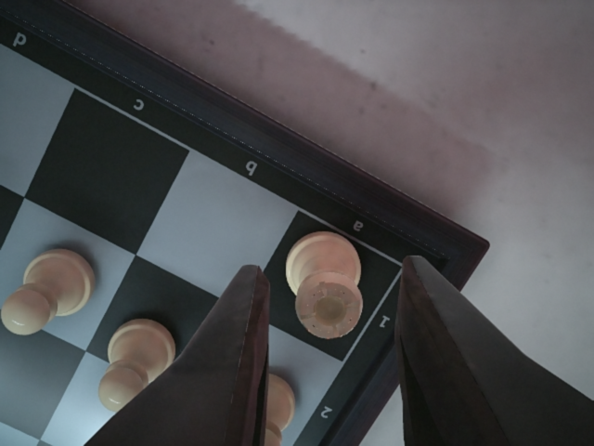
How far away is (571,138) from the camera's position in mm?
149

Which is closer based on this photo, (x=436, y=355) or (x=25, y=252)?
(x=436, y=355)

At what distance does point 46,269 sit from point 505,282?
0.114 m

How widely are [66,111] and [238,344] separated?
7.9 cm

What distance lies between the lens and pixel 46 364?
0.461ft

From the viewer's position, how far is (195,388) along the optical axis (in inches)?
2.49

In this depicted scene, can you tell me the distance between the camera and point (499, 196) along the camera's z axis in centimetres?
15.2

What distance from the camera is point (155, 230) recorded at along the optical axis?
13.3 cm

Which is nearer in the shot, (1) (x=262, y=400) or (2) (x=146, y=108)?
(1) (x=262, y=400)

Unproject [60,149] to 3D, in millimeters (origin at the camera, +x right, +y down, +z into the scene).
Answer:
(-51, -16, 129)

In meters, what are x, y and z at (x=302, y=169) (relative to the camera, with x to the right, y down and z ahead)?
(0.001, -0.012, 0.128)

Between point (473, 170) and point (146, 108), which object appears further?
point (473, 170)

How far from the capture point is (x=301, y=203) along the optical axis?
0.132 m

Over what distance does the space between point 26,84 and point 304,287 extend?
2.89 inches

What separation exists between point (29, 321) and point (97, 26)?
0.197ft

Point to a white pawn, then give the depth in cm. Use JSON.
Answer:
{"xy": [50, 291], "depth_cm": 12.0}

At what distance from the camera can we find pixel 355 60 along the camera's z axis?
0.472 feet

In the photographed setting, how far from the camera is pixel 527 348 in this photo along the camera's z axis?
0.534 ft
